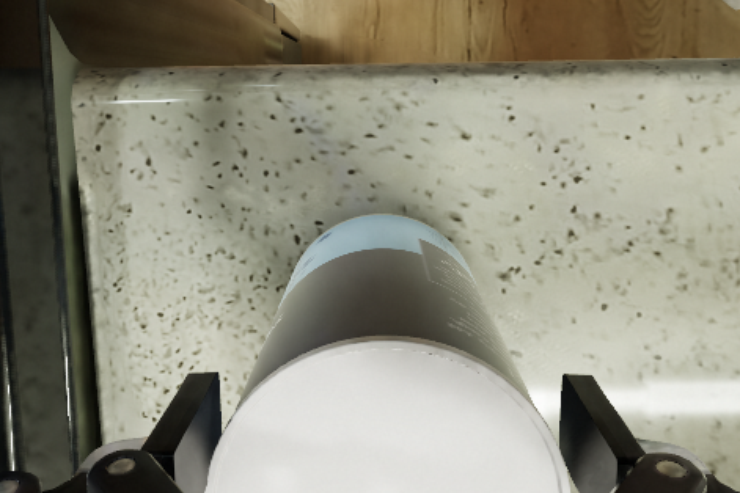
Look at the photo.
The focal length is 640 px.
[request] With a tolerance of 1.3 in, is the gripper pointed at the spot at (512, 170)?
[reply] no
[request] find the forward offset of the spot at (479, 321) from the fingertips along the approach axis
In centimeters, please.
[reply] 1.0 cm
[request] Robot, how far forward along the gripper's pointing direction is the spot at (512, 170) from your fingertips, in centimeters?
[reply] 11.0 cm
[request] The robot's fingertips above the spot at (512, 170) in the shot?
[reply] no
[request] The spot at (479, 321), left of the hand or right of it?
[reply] right
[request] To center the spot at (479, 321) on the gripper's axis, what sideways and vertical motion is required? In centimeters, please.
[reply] 2.6 cm to the right, 1.3 cm up
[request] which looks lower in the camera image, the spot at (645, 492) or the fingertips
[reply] the spot at (645, 492)
